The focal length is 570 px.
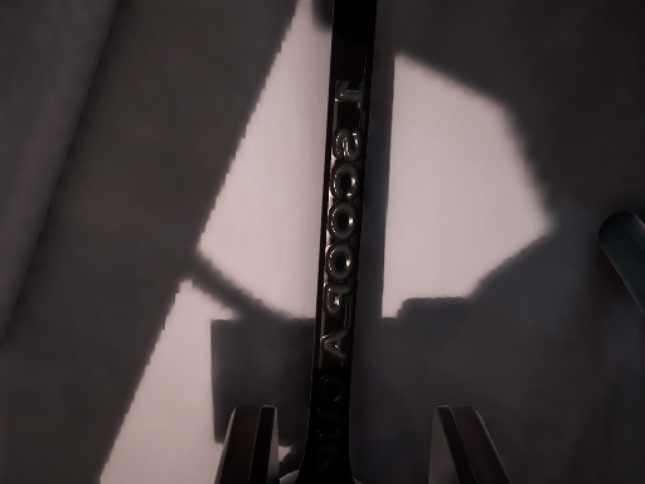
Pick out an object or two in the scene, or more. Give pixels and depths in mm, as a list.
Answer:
- black measuring scoop [338, 212]: 89 mm

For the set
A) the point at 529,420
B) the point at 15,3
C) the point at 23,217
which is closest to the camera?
the point at 15,3

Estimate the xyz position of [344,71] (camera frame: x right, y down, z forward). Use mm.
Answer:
(3, -26, 85)

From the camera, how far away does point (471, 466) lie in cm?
7.4

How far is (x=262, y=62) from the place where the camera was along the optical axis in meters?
0.10

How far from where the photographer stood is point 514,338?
0.11 meters

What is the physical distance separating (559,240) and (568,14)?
1.58 inches

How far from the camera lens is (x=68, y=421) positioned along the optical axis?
0.390 ft

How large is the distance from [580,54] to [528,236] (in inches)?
1.31

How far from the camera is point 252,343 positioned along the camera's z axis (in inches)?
4.50

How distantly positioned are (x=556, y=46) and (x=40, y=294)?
0.347 feet

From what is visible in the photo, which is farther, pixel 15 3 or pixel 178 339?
pixel 178 339

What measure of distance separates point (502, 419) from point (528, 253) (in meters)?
0.04

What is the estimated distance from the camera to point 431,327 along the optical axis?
0.11m

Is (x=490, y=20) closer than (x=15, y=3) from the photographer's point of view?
No

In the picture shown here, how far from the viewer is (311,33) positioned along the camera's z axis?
99 mm

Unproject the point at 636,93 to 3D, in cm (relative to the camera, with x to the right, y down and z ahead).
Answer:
(5.6, -2.6, 10.2)

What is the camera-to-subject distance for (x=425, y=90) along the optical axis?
0.10 meters
